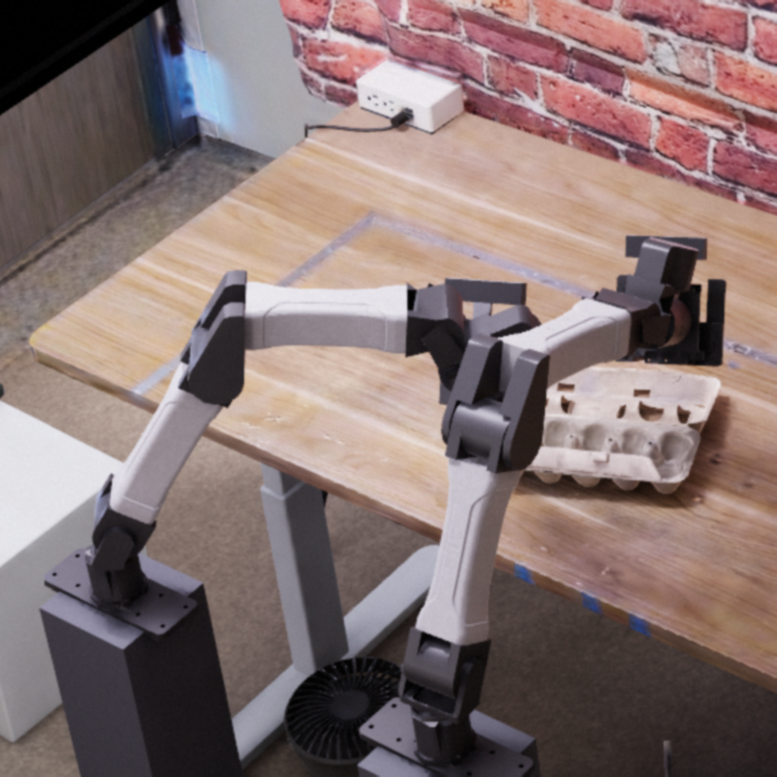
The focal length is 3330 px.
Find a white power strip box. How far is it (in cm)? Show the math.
Pixel: (439, 100)
Endpoints: (359, 78), (458, 113)
Apparent size = √((458 - 359)² + (113 - 78)²) = 105 px
Actual size ≈ 15.2 cm
Distance = focal length · actual size / apparent size = 3330 · 15.2 / 105 = 482.1 cm
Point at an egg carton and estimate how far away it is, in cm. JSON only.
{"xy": [642, 456], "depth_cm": 391.4}
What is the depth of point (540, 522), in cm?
394.0
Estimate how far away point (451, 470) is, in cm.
354.3
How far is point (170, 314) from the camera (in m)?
4.400
